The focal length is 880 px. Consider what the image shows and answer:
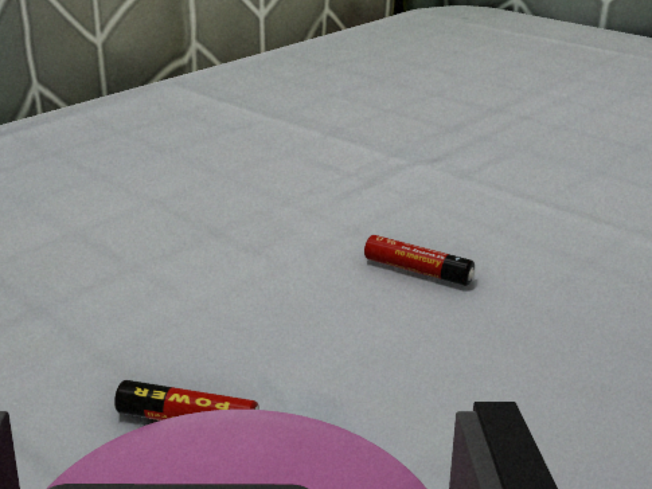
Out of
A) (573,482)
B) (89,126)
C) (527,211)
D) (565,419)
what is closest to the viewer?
(573,482)

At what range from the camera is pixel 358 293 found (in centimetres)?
33.2

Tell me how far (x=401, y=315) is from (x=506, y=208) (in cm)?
10.4

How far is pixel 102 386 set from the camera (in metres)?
0.280

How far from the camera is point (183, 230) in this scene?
377 millimetres

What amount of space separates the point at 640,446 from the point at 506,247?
4.80 inches

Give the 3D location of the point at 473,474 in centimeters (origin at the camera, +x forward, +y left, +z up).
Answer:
(12.6, -2.1, -3.3)

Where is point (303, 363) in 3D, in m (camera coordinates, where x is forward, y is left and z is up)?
(0.292, 0.008, -0.040)

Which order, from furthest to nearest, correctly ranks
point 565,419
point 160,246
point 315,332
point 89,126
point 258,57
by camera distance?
point 258,57 > point 89,126 > point 160,246 > point 315,332 > point 565,419

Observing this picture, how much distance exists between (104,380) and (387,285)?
4.49 inches

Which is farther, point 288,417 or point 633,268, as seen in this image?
point 633,268

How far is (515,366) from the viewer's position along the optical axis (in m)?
0.293

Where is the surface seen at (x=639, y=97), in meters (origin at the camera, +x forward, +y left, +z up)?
(0.535, -0.188, 0.088)

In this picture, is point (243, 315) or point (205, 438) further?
point (243, 315)

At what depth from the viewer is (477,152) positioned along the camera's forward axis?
0.457m

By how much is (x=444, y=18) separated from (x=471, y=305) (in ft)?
1.433

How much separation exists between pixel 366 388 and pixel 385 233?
10.9cm

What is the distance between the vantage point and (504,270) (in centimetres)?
34.8

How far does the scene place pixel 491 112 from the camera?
0.511m

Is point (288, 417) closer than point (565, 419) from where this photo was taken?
Yes

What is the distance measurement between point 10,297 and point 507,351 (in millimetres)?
183

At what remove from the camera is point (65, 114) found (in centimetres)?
50.6

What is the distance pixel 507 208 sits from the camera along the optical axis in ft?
1.305
